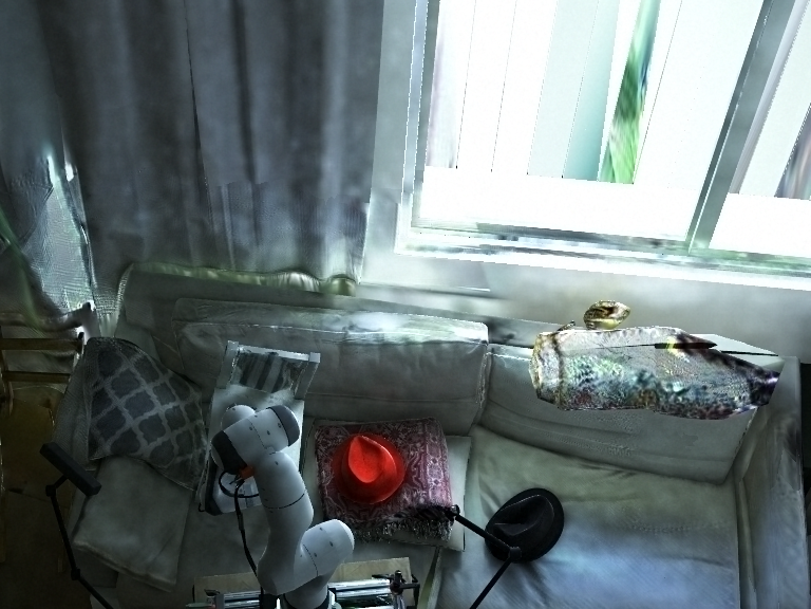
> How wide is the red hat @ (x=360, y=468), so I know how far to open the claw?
0.7 feet
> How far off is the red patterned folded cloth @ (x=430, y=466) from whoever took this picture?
14.3 feet
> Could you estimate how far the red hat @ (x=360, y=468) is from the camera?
14.2 feet
